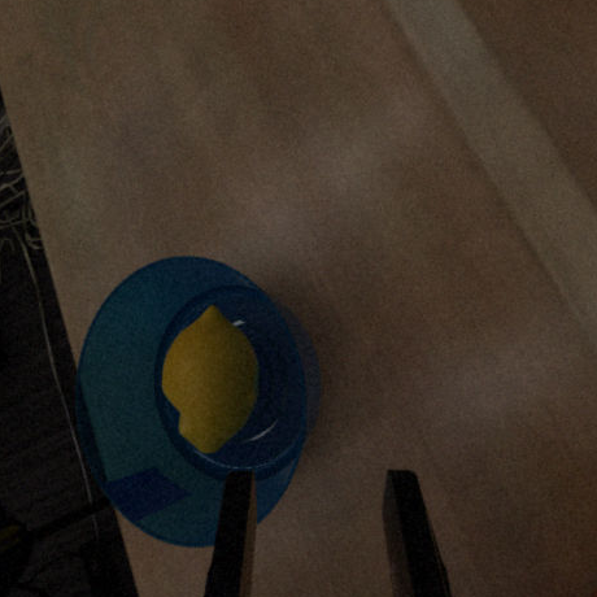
**Checking: how far is the spot at pixel x=435, y=452 from my camera right now (centimetres)?**
20.3 cm

**Compute the norm of the vector from the spot at pixel x=370, y=309 to the spot at pixel x=262, y=47. Use centimetres.**
15.5 cm

**camera-to-spot at pixel x=262, y=47 minus camera-to-spot at pixel x=589, y=123 (centimetres)?**
6.2 cm

